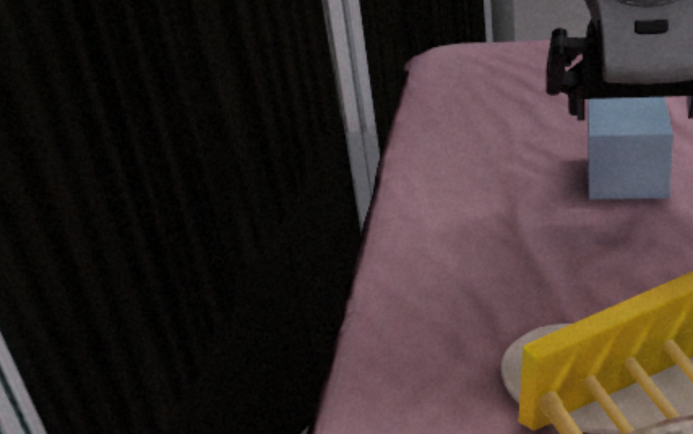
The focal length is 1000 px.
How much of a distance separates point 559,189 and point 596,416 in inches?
11.14

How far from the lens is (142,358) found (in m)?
1.299

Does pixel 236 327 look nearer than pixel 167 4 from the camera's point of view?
No

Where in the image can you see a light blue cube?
(641, 140)

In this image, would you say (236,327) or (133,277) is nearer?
(133,277)

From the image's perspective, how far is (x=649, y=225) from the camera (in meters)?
0.868

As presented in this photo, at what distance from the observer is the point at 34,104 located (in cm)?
105.9

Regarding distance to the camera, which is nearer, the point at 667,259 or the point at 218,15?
the point at 667,259

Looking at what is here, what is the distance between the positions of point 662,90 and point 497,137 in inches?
12.84

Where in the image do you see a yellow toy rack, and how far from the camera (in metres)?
[560,358], 0.650 metres

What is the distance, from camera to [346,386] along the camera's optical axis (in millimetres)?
765

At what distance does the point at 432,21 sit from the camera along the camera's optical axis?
5.861 feet

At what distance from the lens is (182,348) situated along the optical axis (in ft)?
4.438

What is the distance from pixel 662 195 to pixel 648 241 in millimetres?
63

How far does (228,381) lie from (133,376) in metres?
0.184

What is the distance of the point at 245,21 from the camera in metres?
1.255

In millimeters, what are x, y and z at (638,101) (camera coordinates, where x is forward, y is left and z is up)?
(901, -265, 104)

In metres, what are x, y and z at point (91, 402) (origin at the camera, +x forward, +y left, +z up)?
(1.255, 0.318, -0.230)

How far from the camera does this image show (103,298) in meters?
1.216
